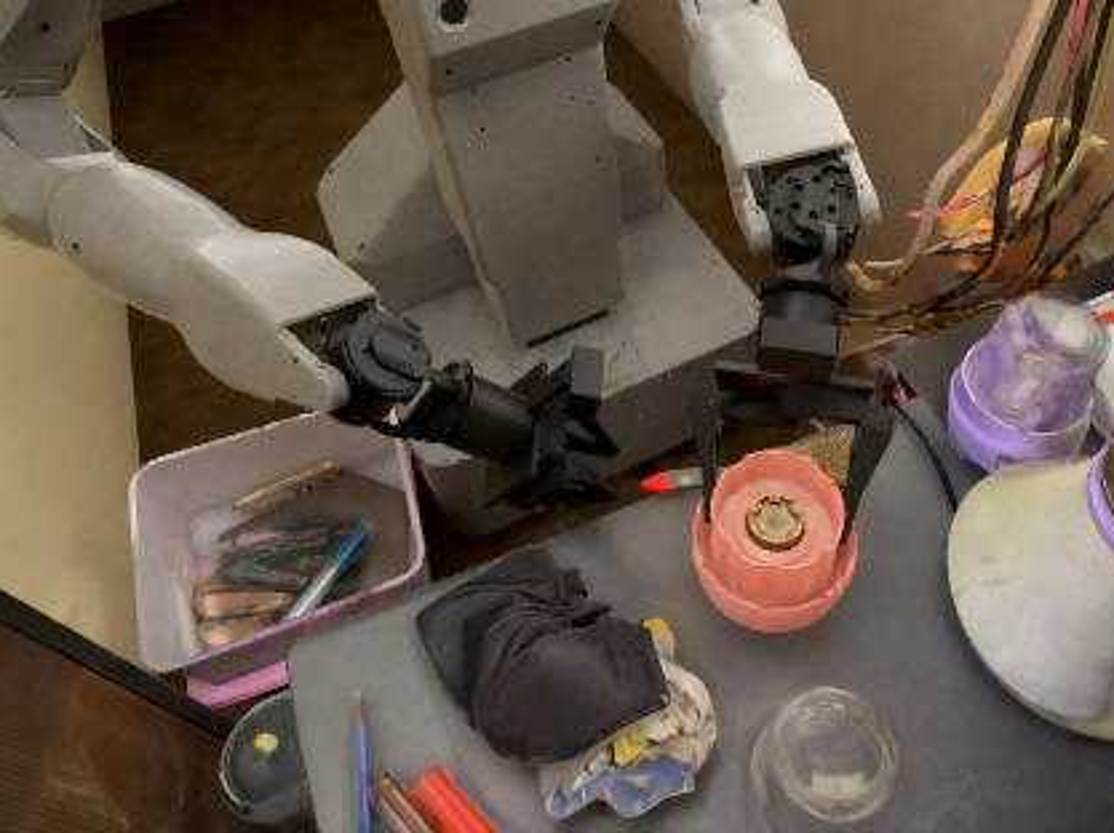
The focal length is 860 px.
**Question:** How wide must the gripper open to fit around the dark grey cloth at (548, 668)?
[1] 129 millimeters
[2] 207 millimeters
**Answer:** [1] 129 millimeters

**Question:** How much distance separates the camera from the plastic tool box at (158, 495)?
[1] 1061 millimeters
[2] 2193 millimeters
**Answer:** [1] 1061 millimeters

